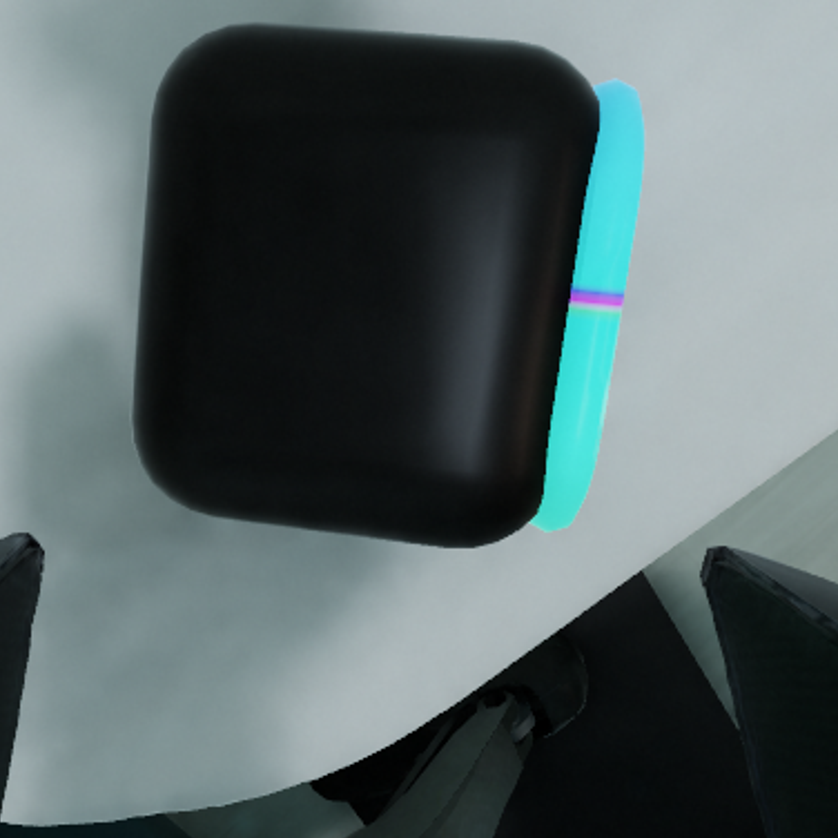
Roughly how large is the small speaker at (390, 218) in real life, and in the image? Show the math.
True span ≈ 7.3 cm
Edge pixels: (366, 536), (405, 31)
Span in pixels = √((405 - 366)² + (536 - 31)²) = 507 px
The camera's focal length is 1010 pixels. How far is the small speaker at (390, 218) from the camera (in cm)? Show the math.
Depth = focal length × true span / span in pixels = 1010 × 7.3 / 507 = 14.5 cm
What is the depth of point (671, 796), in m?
0.72
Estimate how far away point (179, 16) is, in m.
0.22
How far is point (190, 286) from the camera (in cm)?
14.7
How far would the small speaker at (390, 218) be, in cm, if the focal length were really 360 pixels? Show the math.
Depth = focal length × true span / span in pixels = 360 × 7.3 / 507 = 5.2 cm
